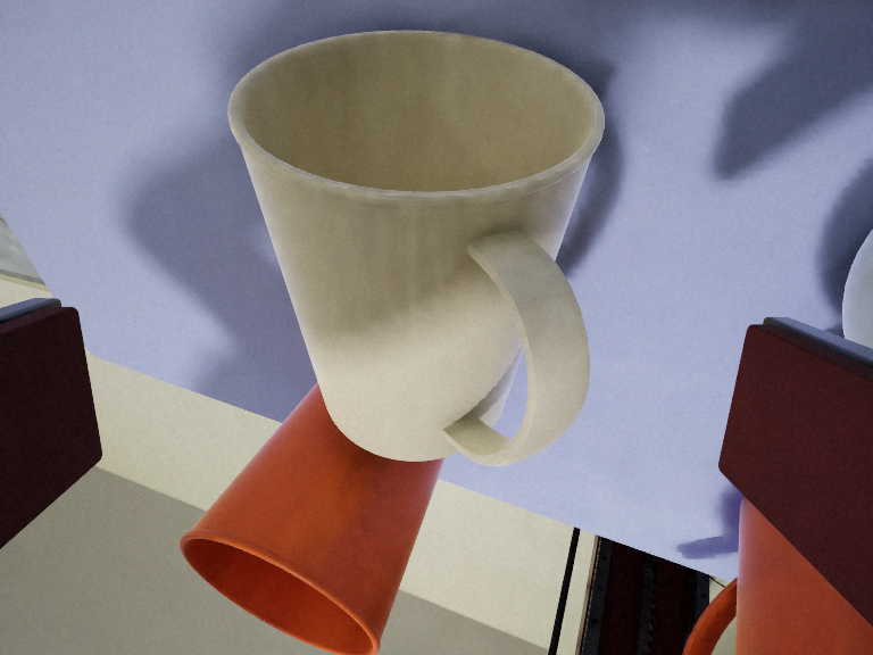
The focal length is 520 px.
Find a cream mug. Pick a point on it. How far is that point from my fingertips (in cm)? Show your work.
Where the fingertips would meet: at (416, 391), depth ≈ 7.5 cm
Cream mug: at (375, 217), depth ≈ 9.3 cm
Ahead = object depth - fingertip depth = 9.3 - 7.5 = 1.8 cm
Right of the fingertips ≈ -0.8 cm
Down from the fingertips ≈ -2.9 cm
Straight-line distance = √(ahead² + right² + down²) = √(1.8² + (-0.8)² + (-2.9)²) = 3.5 cm
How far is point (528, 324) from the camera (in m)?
0.087
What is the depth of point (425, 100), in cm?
15.5
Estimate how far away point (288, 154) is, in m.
0.140
